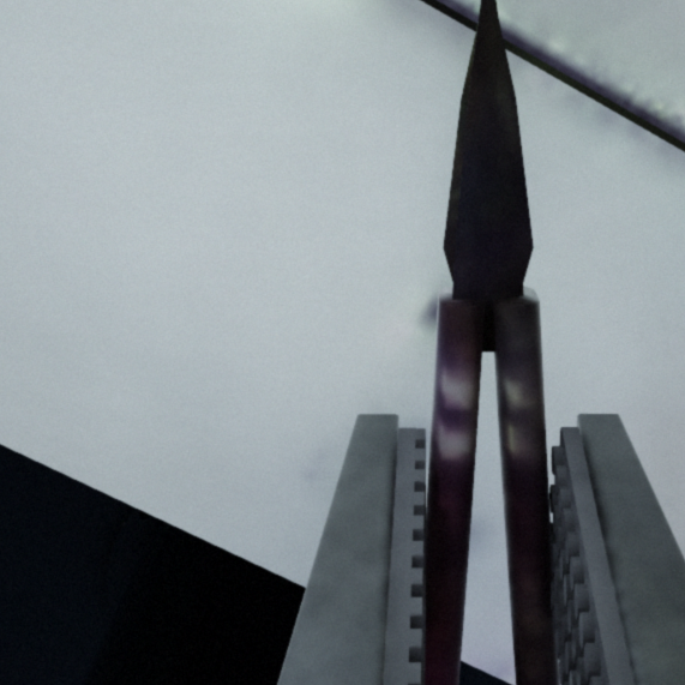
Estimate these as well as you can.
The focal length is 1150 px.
Measured from the camera, is the surface at [30, 527] farther than the dark thread snips @ [491, 149]? (Y/N)
Y.
Tell me the distance between the camera and the surface at [185, 628].
About 0.606 m.
The surface at [185, 628] is how far from the dark thread snips @ [491, 149]?
About 0.521 m.
The surface at [625, 647] nearer to the lens than the surface at [368, 454]? (Y/N)
Y.
What's the camera depth reading for the surface at [431, 618]?
About 0.133 m.
